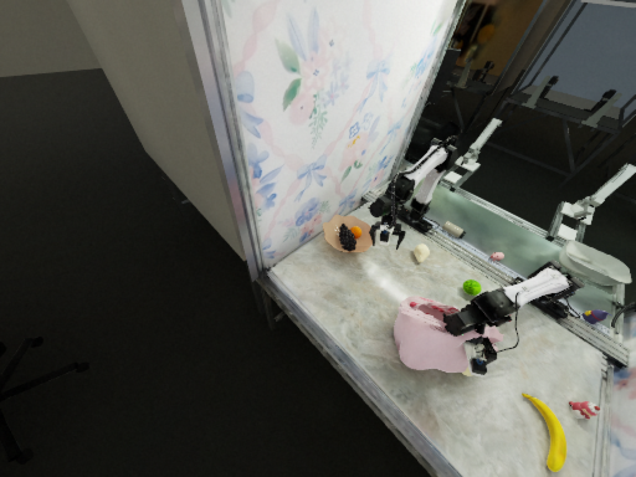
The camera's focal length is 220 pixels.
In camera coordinates, the spot at x=416, y=147 has a depth of 2.200 m.
In camera coordinates, the yellow banana seen at x=558, y=445 has a depth of 0.629 m.
In camera coordinates, the beige scalloped plate seen at x=363, y=245 has a depth of 1.055 m.
In camera coordinates, the spot at x=477, y=429 has a depth of 0.660 m.
In camera coordinates, the pale oval container seen at x=576, y=252 has a depth of 1.135 m.
In camera coordinates, the pink bag seen at x=425, y=343 has a depth of 0.687 m.
The camera is separated from the spot at x=599, y=427 by 0.718 m.
The distance from the camera to the spot at x=337, y=239 comes out to 1.090 m.
